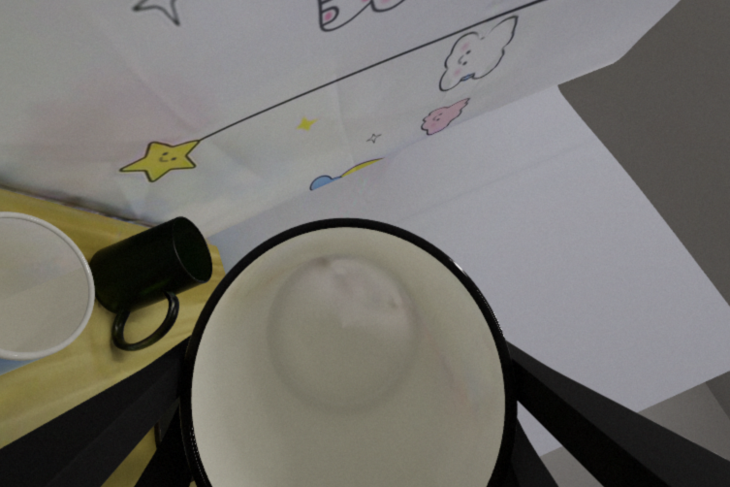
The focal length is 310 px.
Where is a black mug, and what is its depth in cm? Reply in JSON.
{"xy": [118, 287], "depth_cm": 31.4}
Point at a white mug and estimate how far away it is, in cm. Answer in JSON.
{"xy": [330, 332], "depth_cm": 16.1}
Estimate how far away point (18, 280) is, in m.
0.20
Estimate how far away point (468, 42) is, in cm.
39.4
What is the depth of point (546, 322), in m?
0.62
